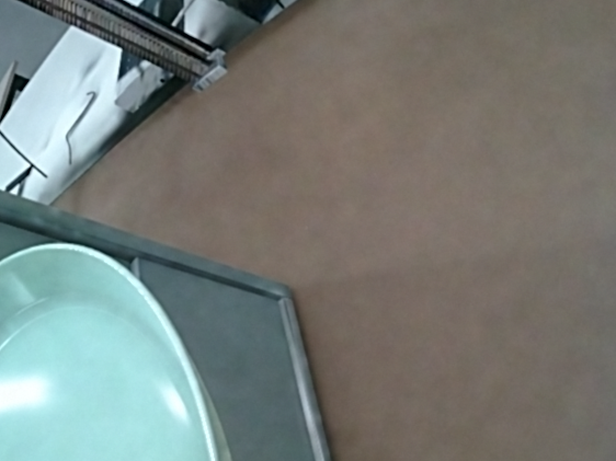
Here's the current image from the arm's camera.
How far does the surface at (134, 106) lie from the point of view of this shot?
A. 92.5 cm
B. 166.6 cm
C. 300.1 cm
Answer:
A
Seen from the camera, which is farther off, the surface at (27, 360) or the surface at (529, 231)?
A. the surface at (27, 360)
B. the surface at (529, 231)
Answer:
B
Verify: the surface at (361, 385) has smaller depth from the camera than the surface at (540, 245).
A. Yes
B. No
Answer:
B
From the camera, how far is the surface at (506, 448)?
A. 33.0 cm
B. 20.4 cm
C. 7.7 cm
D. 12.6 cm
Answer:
A
